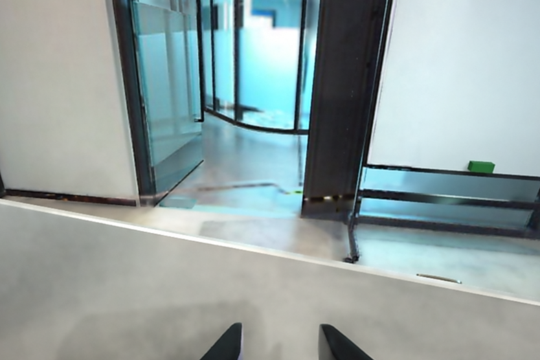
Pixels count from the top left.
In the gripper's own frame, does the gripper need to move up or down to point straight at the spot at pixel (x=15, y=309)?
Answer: Shift down.
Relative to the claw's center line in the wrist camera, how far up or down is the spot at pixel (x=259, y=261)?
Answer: Go 1 centimeter up.
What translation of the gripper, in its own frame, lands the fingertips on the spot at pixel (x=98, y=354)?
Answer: 8 centimeters left, 4 centimeters down and 5 centimeters forward.
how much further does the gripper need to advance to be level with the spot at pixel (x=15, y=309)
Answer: 6 centimeters along the approach axis.
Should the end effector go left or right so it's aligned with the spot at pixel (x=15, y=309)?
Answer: Left for the spot at pixel (x=15, y=309).
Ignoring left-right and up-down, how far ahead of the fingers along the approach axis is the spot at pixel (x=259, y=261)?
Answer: Roughly 3 centimeters ahead of the tips.
